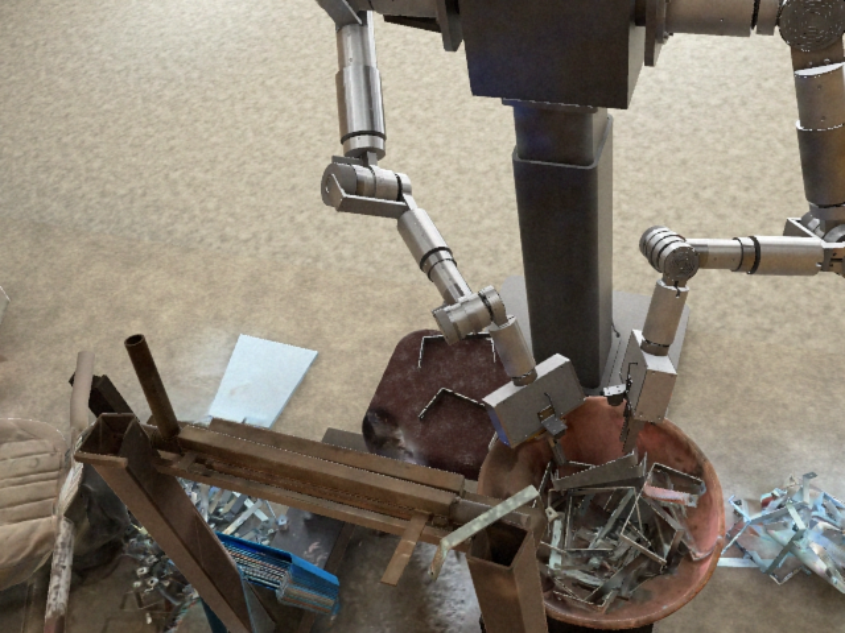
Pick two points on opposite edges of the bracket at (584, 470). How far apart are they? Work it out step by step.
Physical size ≈ 15.0 cm
Endpoints: (552, 481), (638, 453)
Size in pixels = √((638 - 552)² + (481 - 453)²) = 90 px
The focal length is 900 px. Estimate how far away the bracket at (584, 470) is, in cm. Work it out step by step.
Depth = focal length · physical size / size in pixels = 900 · 15.0 / 90 = 150.0 cm
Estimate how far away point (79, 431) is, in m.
2.094
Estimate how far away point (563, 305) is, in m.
1.932
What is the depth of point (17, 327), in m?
2.645
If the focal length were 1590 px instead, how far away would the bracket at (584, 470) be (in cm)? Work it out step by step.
Depth = focal length · physical size / size in pixels = 1590 · 15.0 / 90 = 265.0 cm
